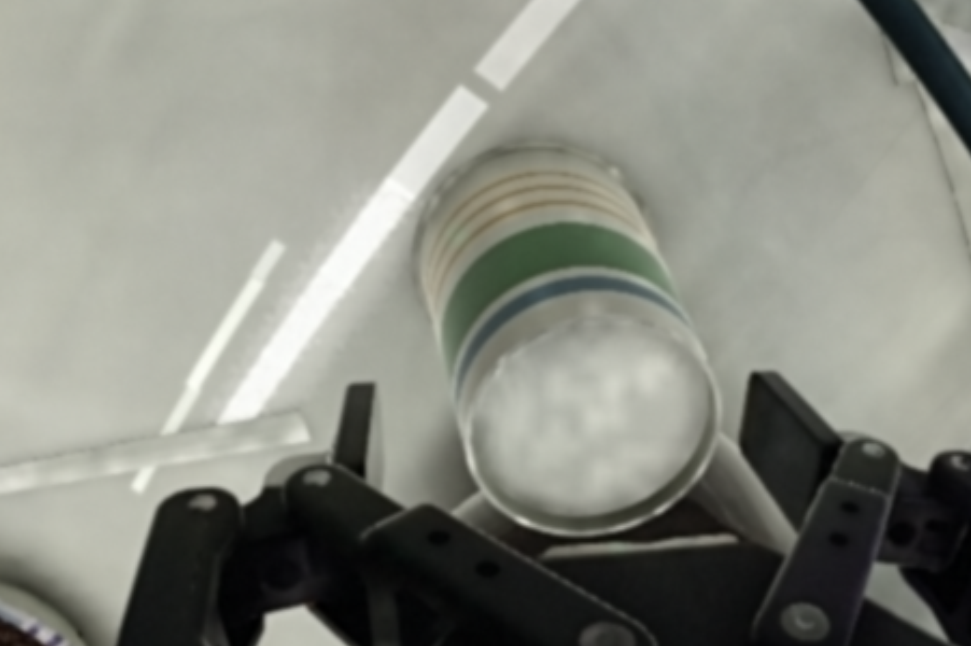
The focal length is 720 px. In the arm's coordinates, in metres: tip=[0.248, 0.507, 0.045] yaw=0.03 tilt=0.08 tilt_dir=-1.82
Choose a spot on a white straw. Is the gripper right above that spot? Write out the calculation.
White straw: pixel (20, 479)
Spot straight below the gripper: (519, 257)
Offset right in the image ≈ -0.233 m
Offset up in the image ≈ -0.092 m
Image right, in the arm's axes = (cos(yaw), sin(yaw)) = (cos(0.03), sin(0.03)) = (1.000, 0.030)
Image up, in the arm's axes = (-sin(yaw), cos(yaw)) = (-0.030, 1.000)
Move = offset right × image right + offset up × image up = -0.233 × (1.000, 0.030) + (-0.092) × (-0.030, 1.000) = (-0.230, -0.099) m
Target = tip + move = (0.248, 0.507) + (-0.230, -0.099) = (0.018, 0.408) m
Length of the move = √((-0.230)² + (-0.099)²) = 0.250 m
Lined up (within 0.02 m)? 0.250 ≥ 0.02, so no
